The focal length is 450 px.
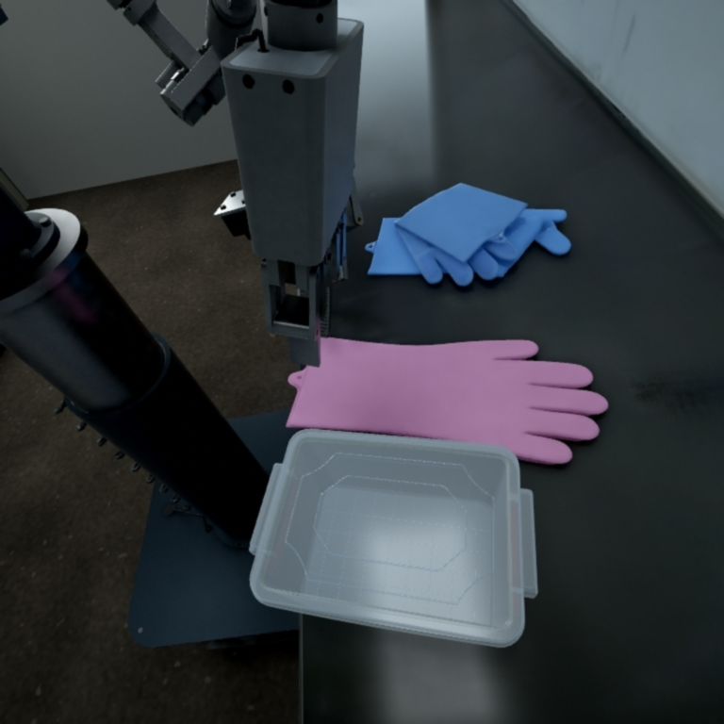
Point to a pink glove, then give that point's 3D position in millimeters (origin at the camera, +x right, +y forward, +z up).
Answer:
[420, 397], at (65, 499, -39)

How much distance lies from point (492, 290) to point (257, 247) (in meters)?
0.419

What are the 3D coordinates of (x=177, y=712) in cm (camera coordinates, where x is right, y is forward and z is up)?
(-43.6, 107.2, -82.9)

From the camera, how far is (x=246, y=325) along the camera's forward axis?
5.986 feet

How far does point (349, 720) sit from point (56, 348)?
46.7cm

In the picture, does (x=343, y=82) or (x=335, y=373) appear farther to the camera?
(x=335, y=373)

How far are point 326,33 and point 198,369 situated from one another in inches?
64.79

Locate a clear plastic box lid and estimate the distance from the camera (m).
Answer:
(426, 529), 0.335 m

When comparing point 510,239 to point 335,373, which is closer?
point 335,373

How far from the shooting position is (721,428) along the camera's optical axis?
442 mm

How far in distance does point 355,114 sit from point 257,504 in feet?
2.776

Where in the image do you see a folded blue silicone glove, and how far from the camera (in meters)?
(425,232), 0.645 meters

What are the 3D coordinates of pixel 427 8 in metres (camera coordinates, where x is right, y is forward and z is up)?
(0.188, 1.297, 1.011)

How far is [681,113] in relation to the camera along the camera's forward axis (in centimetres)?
66.1

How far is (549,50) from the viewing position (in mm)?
1014

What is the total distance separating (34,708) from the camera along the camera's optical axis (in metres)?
1.120

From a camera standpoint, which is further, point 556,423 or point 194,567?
point 194,567

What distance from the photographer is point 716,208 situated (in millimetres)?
621

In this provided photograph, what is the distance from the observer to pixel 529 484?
1.434ft

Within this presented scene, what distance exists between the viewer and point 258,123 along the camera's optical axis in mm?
196
